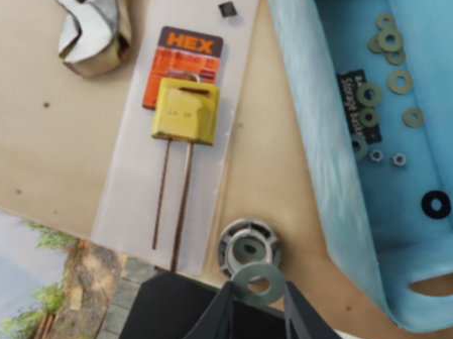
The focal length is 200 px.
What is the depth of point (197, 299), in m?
0.643
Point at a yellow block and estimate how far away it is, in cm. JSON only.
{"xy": [197, 105], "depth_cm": 15.4}
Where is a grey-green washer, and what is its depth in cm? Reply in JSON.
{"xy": [363, 147], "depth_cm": 16.9}
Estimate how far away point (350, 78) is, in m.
0.176
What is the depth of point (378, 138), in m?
0.172
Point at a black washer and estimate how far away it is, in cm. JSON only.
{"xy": [441, 215], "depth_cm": 16.5}
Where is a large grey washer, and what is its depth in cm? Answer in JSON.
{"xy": [250, 268], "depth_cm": 8.9}
